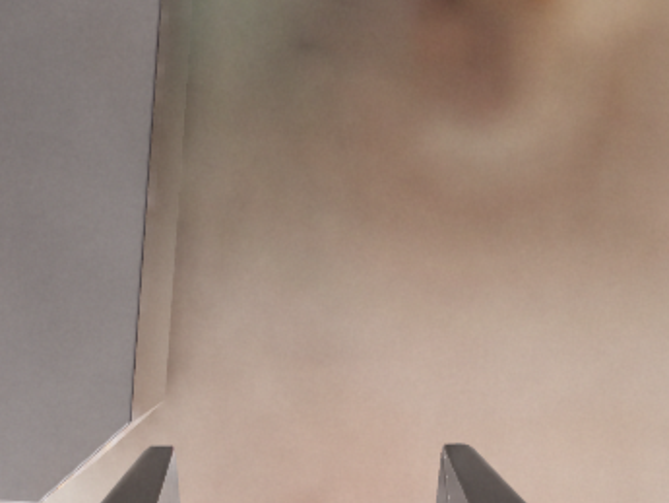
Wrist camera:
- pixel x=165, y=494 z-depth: 9.7cm
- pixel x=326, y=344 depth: 96.0cm
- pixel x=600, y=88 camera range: 99.4cm
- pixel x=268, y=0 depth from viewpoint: 98.1cm
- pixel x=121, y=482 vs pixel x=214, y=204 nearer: pixel x=121, y=482
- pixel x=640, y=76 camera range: 99.7cm
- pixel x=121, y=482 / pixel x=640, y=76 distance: 98.1cm
